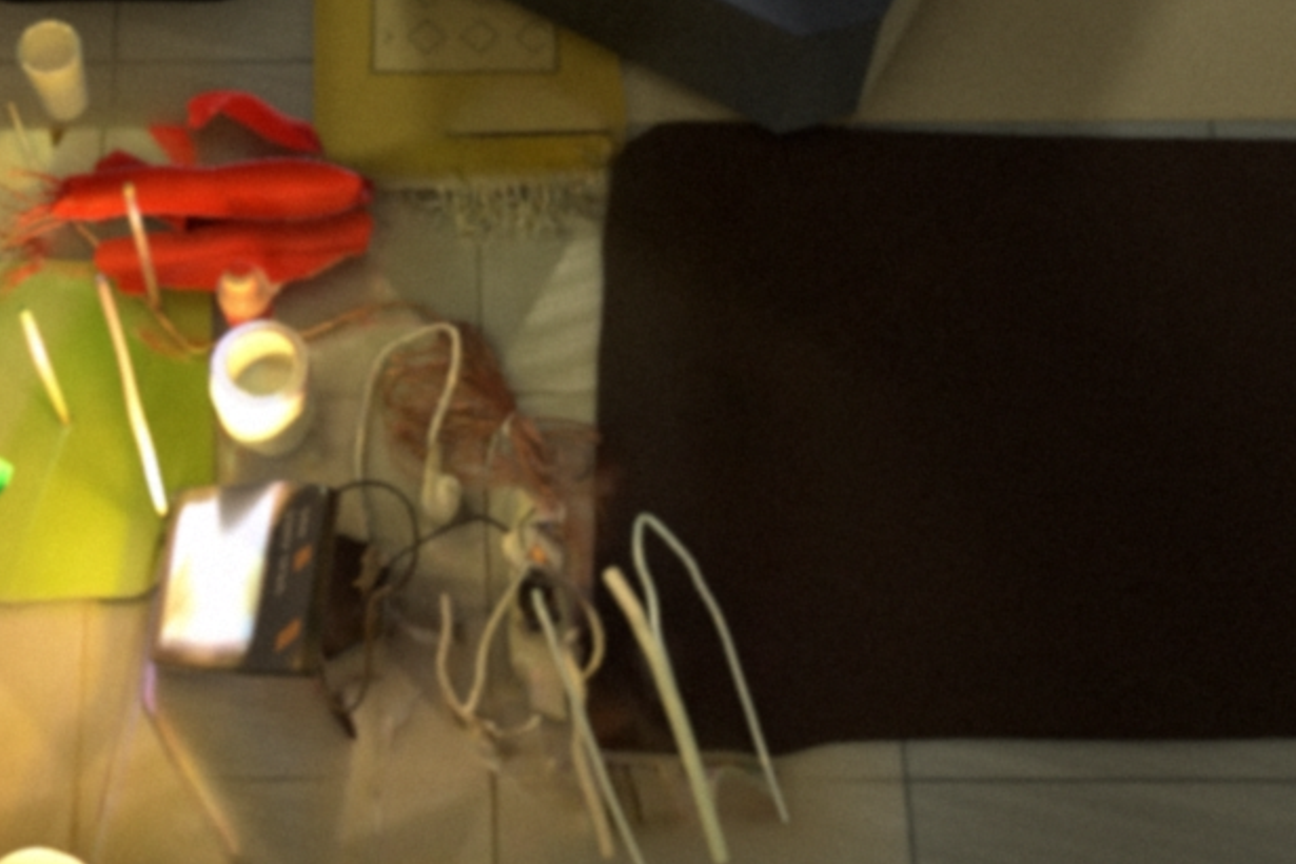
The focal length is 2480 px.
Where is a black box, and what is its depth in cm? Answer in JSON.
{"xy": [258, 605], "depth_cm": 239.7}
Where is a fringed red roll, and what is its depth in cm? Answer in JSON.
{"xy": [283, 197], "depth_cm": 260.0}
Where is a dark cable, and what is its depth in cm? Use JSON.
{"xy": [369, 576], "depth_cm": 241.2}
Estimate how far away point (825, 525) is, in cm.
252.4
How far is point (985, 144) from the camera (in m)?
2.692
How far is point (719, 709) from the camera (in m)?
2.451
